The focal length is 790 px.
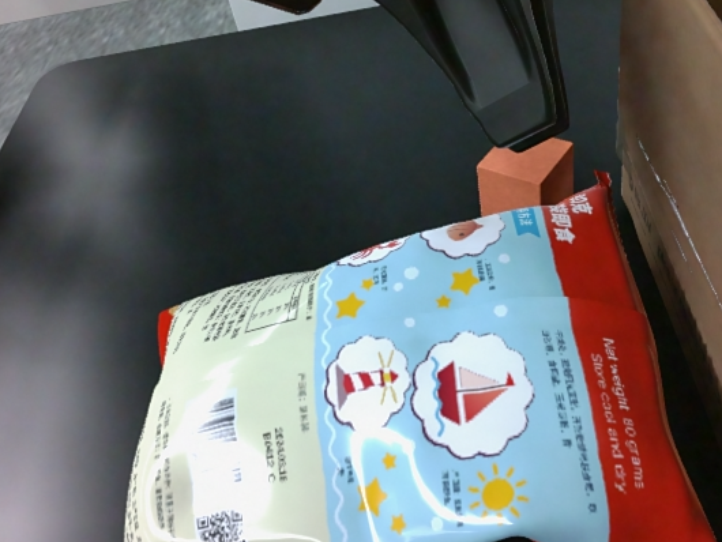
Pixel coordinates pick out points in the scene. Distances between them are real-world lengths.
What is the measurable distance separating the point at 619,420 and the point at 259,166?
304mm

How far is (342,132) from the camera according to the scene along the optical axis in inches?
19.16

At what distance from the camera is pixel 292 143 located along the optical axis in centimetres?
48.8

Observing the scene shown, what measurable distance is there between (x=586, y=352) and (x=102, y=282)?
280 millimetres

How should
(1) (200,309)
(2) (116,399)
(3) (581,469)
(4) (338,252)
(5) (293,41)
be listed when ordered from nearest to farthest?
(3) (581,469)
(1) (200,309)
(2) (116,399)
(4) (338,252)
(5) (293,41)

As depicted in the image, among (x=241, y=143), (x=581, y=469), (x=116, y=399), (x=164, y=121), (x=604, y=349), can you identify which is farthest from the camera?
(x=164, y=121)

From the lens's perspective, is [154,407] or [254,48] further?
[254,48]

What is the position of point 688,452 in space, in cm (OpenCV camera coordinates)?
(12.3, 6.8, 29.4)

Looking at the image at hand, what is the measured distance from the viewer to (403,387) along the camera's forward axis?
24.4cm

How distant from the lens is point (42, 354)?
15.60 inches

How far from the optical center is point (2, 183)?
20.38 inches

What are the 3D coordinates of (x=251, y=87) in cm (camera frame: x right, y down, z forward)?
(-7.6, -12.7, 54.6)

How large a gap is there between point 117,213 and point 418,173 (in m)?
0.181

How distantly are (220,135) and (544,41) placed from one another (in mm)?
297

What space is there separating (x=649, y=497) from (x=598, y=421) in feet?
0.079

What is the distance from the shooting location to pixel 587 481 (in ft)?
0.706

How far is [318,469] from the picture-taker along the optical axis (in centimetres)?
24.2

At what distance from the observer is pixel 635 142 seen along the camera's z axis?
33.3 centimetres

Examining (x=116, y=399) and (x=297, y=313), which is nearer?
(x=297, y=313)

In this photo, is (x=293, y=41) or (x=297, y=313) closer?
(x=297, y=313)

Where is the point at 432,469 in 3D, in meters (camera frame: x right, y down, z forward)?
(0.021, 0.057, 0.227)

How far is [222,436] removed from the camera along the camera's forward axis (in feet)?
0.834

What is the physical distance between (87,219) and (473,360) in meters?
0.306
